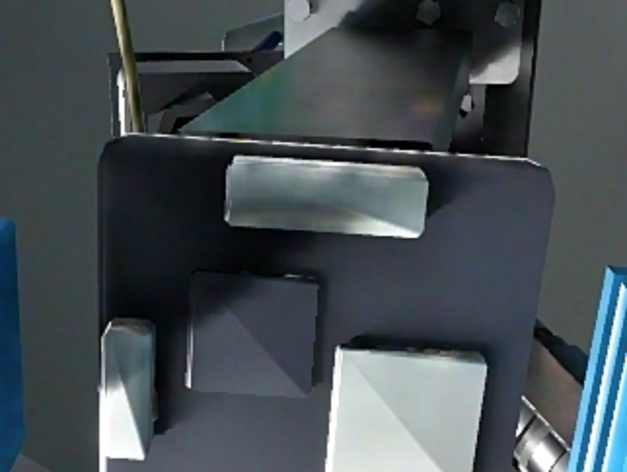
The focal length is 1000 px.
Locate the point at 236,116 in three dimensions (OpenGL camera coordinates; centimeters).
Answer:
(-0.7, 1.1, -9.5)

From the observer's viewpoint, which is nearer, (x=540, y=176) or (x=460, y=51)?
(x=540, y=176)

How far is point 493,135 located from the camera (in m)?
0.178

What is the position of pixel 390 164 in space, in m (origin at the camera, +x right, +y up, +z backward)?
(0.006, 0.006, -0.083)

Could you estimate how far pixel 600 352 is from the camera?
8.2 centimetres

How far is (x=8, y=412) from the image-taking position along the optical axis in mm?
82

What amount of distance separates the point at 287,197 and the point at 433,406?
0.023 m

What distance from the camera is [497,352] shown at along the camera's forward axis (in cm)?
8.8

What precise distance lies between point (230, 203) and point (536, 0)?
0.351 ft

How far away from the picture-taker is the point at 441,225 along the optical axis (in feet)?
0.277

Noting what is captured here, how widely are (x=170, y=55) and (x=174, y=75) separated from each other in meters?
0.016

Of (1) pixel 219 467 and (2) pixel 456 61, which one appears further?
(2) pixel 456 61

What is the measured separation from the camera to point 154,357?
8.8cm

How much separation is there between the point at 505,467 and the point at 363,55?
0.205 feet

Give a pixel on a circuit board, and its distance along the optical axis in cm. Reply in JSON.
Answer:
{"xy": [256, 311], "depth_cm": 8.5}

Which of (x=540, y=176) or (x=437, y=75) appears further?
(x=437, y=75)

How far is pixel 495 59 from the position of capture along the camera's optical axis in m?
0.161

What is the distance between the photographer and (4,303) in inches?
3.14
